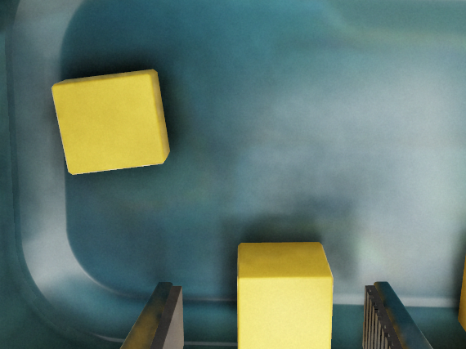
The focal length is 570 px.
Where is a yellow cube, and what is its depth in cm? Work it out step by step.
Position in the image: (288, 312)
Endpoints: (237, 302), (332, 302)
Span in pixels = 332 - 237 = 95 px
True span ≈ 2.9 cm
Distance = focal length · true span / span in pixels = 570 · 2.9 / 95 = 17.4 cm
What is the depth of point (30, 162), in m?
0.182
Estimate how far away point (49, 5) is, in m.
0.172
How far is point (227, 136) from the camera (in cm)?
18.6
